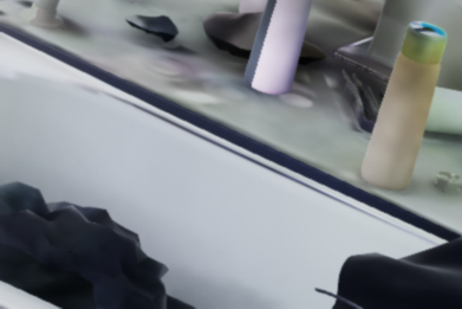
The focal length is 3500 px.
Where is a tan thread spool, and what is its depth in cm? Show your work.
Location: (385, 166)
Edges: (381, 188), (432, 24)
Span in the image = sqrt((432 - 381)^2 + (188 - 24)^2) = 172 px
Physical span ≈ 12.6 cm
Depth = focal length * physical span / span in the image = 3500 * 12.6 / 172 = 256.4 cm
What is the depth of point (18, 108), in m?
2.620
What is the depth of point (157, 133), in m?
2.597
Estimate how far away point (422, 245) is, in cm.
252.1
